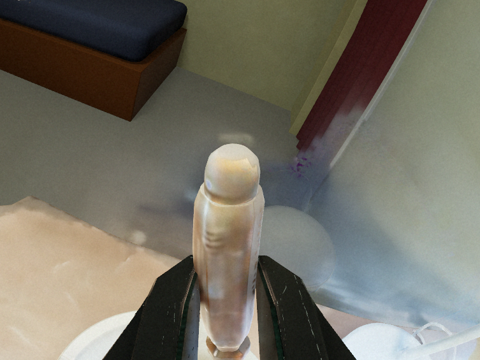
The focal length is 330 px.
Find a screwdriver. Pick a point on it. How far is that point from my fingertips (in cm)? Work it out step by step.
Where the fingertips would meet: at (228, 261), depth ≈ 8.8 cm
Screwdriver: at (241, 204), depth ≈ 6.4 cm
Ahead = object depth − fingertip depth = 6.4 − 8.8 = -2.4 cm
Right of the fingertips ≈ 0.2 cm
Down from the fingertips ≈ -2.1 cm
Straight-line distance = √(ahead² + right² + down²) = √((-2.4)² + 0.2² + (-2.1)²) = 3.2 cm
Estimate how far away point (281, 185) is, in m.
1.07
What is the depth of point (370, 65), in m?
1.22
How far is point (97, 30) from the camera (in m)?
1.32
